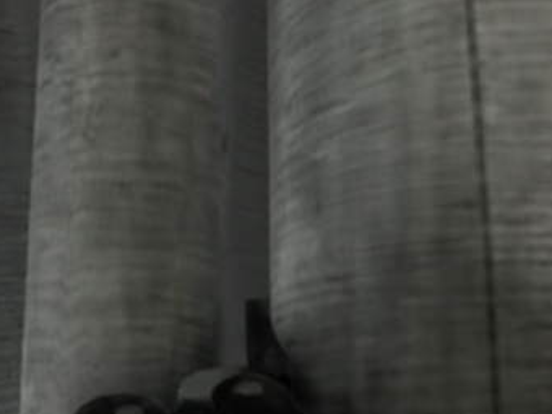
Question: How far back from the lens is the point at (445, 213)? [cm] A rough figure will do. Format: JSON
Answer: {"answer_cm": 13}

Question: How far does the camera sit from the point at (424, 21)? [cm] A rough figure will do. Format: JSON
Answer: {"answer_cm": 13}

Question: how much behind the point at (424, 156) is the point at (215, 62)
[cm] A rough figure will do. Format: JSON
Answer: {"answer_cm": 4}

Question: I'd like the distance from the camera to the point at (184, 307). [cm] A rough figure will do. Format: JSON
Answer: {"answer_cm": 15}

